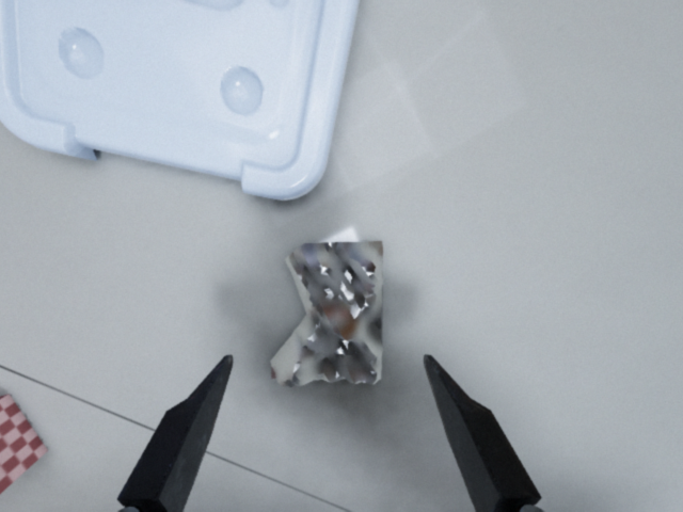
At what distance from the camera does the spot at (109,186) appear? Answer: 6.2 in
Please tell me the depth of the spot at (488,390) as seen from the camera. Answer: 8.4 in
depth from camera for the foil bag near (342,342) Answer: 7.5 in
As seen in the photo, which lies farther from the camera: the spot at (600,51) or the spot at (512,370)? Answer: the spot at (512,370)
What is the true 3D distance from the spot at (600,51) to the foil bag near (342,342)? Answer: 9.7 in
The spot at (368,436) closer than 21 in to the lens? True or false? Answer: true
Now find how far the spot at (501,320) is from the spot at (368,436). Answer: 5.8 in
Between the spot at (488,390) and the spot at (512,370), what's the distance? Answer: 1.0 in
